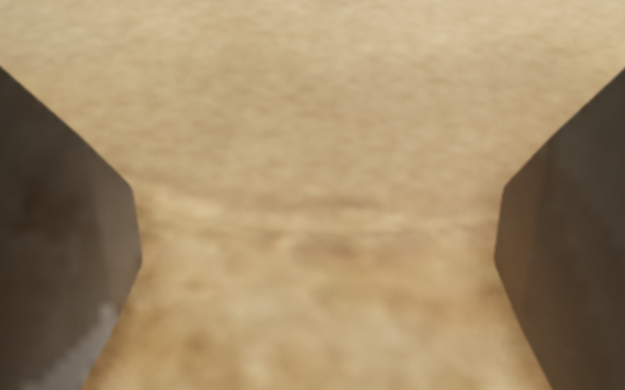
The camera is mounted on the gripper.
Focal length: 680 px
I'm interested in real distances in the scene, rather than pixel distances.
<question>Let me check the distance from the spot at pixel 393,129 to the spot at pixel 469,104.</question>
<answer>approx. 0.6 inches</answer>
<question>Camera distance of the spot at pixel 48,243?</question>
<answer>approx. 2.5 inches</answer>
<question>How far from the spot at pixel 236,44 is the spot at pixel 477,227?</question>
<answer>approx. 2.4 inches</answer>
